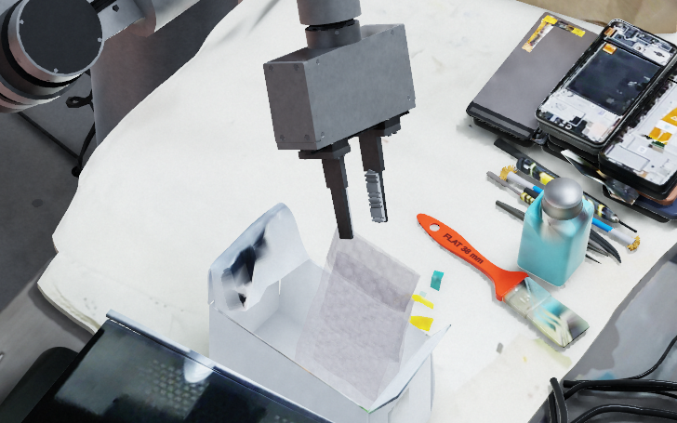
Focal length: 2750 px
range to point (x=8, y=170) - 3.10 metres
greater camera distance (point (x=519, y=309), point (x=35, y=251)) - point (x=35, y=251)
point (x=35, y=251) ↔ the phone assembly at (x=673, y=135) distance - 0.80 metres
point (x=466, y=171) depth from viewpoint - 2.60 metres
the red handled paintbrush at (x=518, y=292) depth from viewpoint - 2.49 metres
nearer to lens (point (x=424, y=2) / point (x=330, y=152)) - point (x=330, y=152)
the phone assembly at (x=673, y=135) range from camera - 2.58 metres
